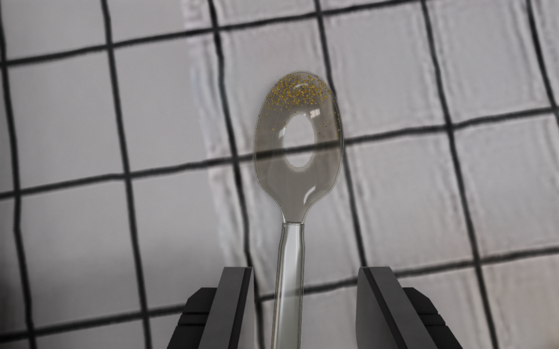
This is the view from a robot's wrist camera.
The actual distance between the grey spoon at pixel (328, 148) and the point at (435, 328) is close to 3.0 inches.
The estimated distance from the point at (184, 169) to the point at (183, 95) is 1.0 inches.
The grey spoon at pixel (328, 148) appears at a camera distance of 6.0 inches.
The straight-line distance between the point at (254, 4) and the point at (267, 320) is 4.4 inches.
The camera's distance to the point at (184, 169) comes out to 6.1 inches.
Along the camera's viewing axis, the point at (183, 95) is 6.2 inches out.
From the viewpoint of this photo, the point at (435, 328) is 3.4 inches away.
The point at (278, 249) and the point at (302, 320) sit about 1.0 inches from each other.
